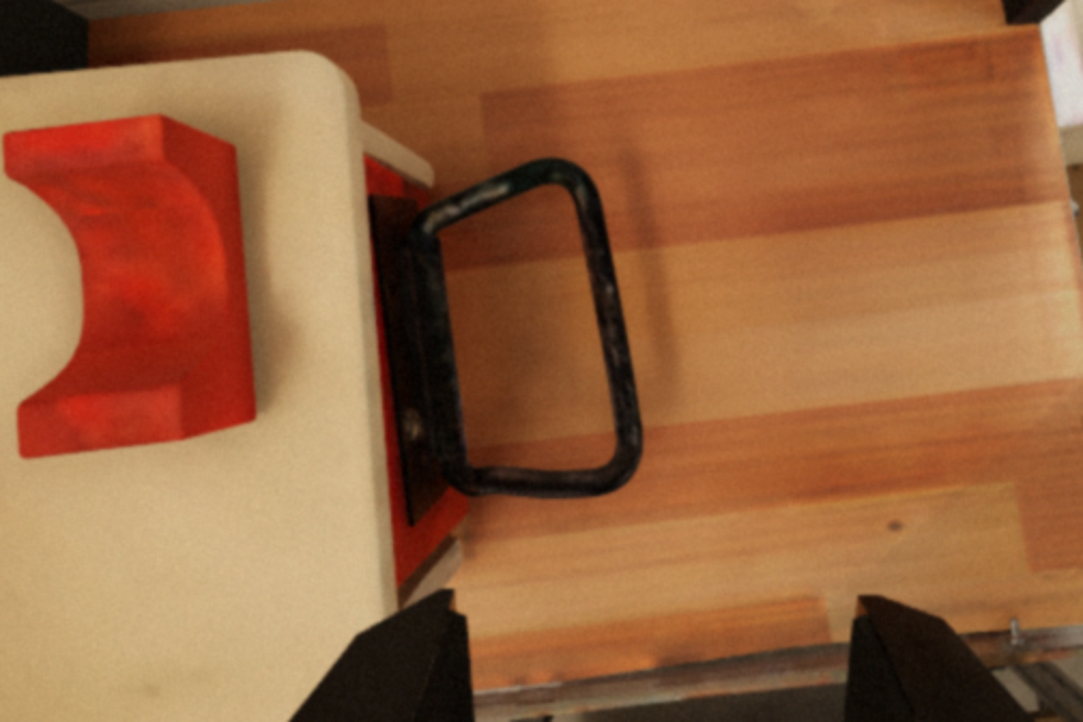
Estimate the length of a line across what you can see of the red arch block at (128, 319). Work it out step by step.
True span ≈ 6.0 cm
Endpoints: (113, 120), (138, 444)
Span in the image = sqrt((138 - 113)^2 + (444 - 120)^2) = 325 px
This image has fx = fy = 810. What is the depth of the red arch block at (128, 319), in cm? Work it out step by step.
Depth = focal length * true span / span in the image = 810 * 6.0 / 325 = 15.0 cm
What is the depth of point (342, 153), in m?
0.180
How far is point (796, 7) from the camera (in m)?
0.289
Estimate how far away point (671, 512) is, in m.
0.274
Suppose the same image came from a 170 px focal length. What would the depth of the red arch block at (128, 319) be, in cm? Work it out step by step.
Depth = focal length * true span / span in the image = 170 * 6.0 / 325 = 3.1 cm
